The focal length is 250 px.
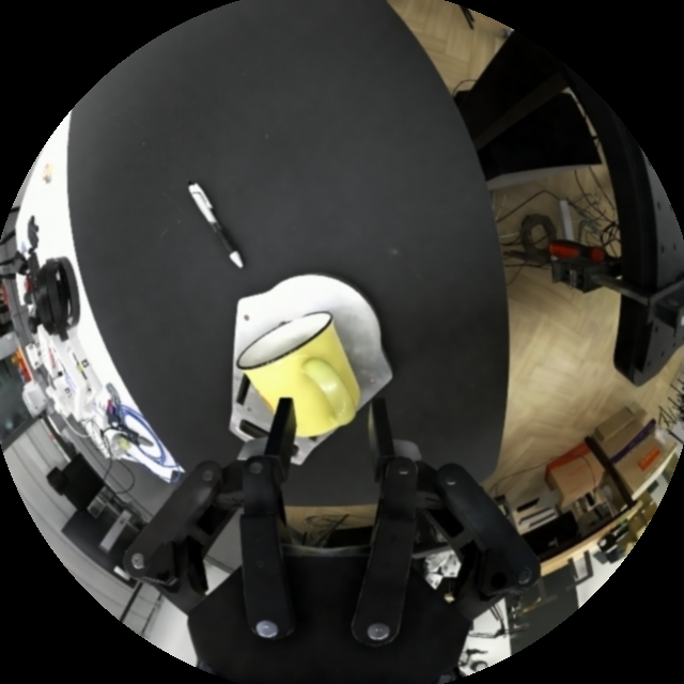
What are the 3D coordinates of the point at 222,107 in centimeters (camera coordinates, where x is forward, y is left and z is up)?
(17.6, 14.5, 28.6)

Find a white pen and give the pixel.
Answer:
(192,188)

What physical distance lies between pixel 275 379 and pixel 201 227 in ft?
0.71

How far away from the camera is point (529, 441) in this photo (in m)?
1.22

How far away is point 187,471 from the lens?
468mm

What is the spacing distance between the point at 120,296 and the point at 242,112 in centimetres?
34.4

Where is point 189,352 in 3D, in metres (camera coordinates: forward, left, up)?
(0.315, 0.225, -0.015)

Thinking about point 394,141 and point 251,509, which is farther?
point 394,141

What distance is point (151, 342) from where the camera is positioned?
0.32 metres

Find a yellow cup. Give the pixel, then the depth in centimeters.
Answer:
(322,402), 19.2 centimeters

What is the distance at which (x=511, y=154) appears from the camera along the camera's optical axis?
0.34 m

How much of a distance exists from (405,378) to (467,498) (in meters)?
0.23

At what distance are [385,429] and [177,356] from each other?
1.152ft

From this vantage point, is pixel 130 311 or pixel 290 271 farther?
pixel 130 311

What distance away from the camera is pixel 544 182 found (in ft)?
2.18

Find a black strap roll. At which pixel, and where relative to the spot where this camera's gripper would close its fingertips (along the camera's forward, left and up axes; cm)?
[72, 288], offset (18.7, 62.8, 16.4)

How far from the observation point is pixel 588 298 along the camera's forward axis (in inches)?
32.35

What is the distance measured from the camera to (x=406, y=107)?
16.6 centimetres

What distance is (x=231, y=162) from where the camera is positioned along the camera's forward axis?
0.21 metres

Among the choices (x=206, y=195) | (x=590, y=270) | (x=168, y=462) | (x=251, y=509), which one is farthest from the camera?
(x=168, y=462)
